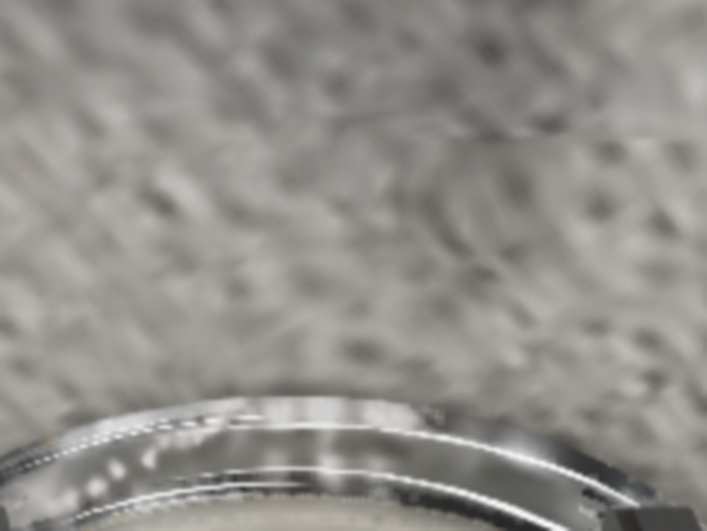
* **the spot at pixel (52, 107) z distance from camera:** 16.8 cm.
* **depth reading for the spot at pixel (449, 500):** 19.3 cm.
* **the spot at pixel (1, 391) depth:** 18.8 cm.
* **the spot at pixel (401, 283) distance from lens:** 18.1 cm.
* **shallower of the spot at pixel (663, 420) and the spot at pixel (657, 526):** The spot at pixel (657, 526).
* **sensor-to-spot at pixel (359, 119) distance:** 16.9 cm.
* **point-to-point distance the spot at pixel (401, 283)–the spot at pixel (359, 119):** 2.0 cm.
